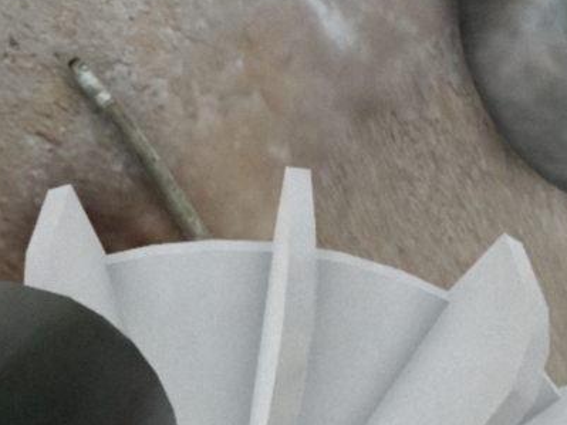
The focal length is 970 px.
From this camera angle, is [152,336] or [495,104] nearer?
[152,336]

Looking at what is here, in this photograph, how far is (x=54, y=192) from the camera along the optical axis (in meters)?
0.094

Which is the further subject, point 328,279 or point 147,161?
point 147,161

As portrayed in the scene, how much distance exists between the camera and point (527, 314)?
8.9 centimetres

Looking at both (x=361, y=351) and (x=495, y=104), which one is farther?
(x=495, y=104)

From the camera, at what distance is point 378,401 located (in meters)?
0.104

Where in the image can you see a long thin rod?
(189, 228)

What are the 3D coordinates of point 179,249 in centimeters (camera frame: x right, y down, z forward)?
(-1.1, 0.4, 9.8)

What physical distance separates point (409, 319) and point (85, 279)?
3.4cm

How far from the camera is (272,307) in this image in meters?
0.092

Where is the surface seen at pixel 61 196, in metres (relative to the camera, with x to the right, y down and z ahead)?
(-0.021, -0.002, 0.093)

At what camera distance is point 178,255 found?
98mm

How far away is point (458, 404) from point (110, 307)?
3.5 cm

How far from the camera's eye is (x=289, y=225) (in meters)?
0.086

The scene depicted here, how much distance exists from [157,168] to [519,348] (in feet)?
0.559

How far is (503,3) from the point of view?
0.328 meters

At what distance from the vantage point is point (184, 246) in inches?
3.87

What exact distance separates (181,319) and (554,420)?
0.043m
